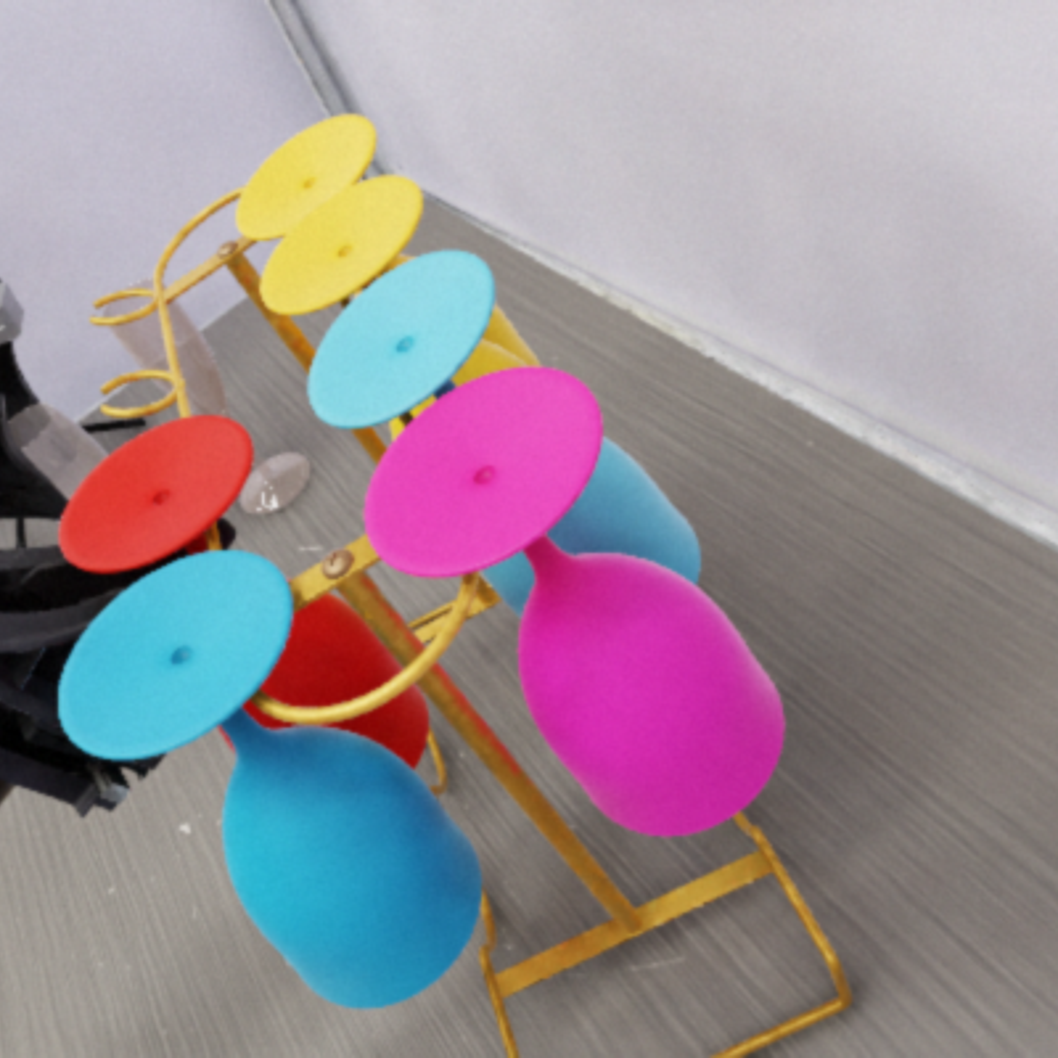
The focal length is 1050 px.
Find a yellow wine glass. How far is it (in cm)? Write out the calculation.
Location: (294, 178)
Opposite edges: (237, 224), (372, 125)
Span in the image = √((372 - 237)² + (224 - 125)²) = 167 px
True span ≈ 7.5 cm
Depth = focal length × true span / span in the image = 1050 × 7.5 / 167 = 47.2 cm
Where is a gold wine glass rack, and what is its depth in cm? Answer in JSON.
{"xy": [406, 646], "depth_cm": 33.2}
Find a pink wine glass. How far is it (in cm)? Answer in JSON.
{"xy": [495, 490], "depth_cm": 29.3}
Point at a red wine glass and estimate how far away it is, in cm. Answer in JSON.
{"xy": [170, 477], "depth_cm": 37.6}
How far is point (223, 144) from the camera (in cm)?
117.3
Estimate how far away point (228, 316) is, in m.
1.163
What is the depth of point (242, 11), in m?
1.115
